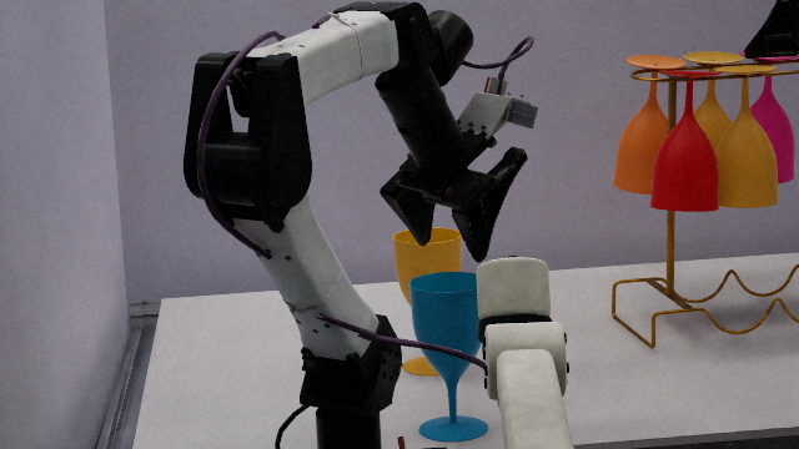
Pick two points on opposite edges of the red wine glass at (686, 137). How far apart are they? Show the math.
Physical size ≈ 16.7 cm
Endpoints: (684, 211), (688, 71)
Size in the image = √((688 − 684)² + (211 − 71)²) = 140 px
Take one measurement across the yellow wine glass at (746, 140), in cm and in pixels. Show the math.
Physical size ≈ 17.8 cm
Endpoints: (745, 65), (747, 208)
Size in the image = √((747 − 745)² + (208 − 65)²) = 143 px
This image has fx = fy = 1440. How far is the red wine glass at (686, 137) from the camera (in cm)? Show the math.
Distance = focal length × physical size / size in the image = 1440 × 16.7 / 140 = 171.8 cm
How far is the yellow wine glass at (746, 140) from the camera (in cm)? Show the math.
Distance = focal length × physical size / size in the image = 1440 × 17.8 / 143 = 179.2 cm
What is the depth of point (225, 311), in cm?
204.2
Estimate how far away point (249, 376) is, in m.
1.757
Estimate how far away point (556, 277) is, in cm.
213.8
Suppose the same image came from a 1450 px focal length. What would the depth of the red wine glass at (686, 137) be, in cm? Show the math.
Distance = focal length × physical size / size in the image = 1450 × 16.7 / 140 = 173.0 cm
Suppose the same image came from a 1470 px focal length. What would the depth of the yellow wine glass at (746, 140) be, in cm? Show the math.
Distance = focal length × physical size / size in the image = 1470 × 17.8 / 143 = 183.0 cm
